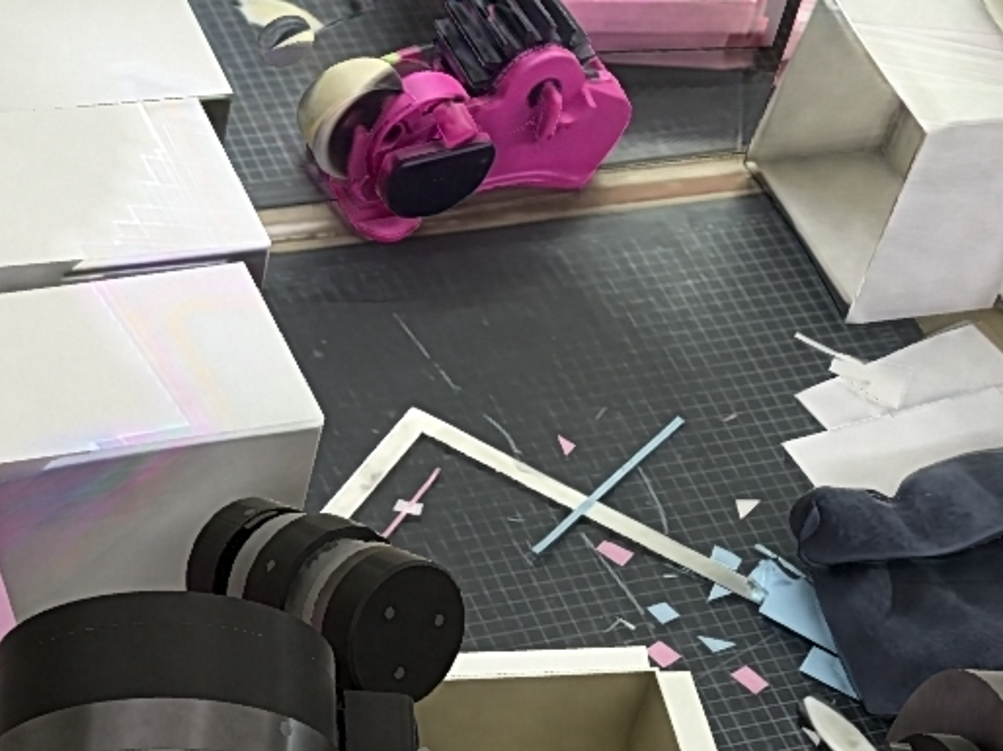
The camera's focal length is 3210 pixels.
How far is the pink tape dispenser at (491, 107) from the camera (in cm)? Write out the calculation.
Physical span ≈ 17.7 cm
Edge pixels: (336, 196), (593, 49)
Apparent span = √((593 - 336)² + (196 - 49)²) = 296 px
Distance from the camera = focal length × physical span / apparent span = 3210 × 17.7 / 296 = 191.9 cm
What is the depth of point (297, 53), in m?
1.95
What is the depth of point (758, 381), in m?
1.91
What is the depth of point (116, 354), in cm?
135.5
